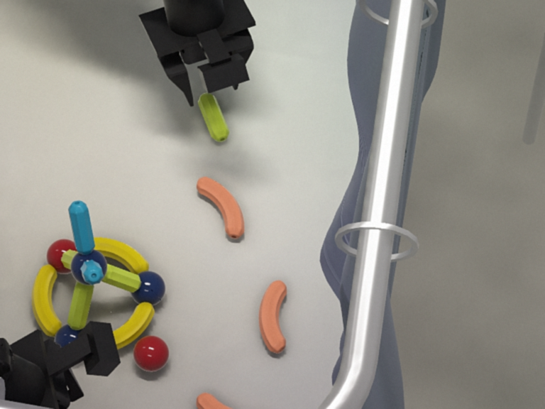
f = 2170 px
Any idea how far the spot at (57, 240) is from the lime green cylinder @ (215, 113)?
0.21 meters
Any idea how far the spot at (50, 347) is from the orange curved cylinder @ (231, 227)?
0.26 meters
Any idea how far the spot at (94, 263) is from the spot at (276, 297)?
0.21 meters
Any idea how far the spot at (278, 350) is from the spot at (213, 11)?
0.34 meters
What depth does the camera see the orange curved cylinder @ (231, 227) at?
2.17 meters
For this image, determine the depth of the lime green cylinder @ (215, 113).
2.23 meters
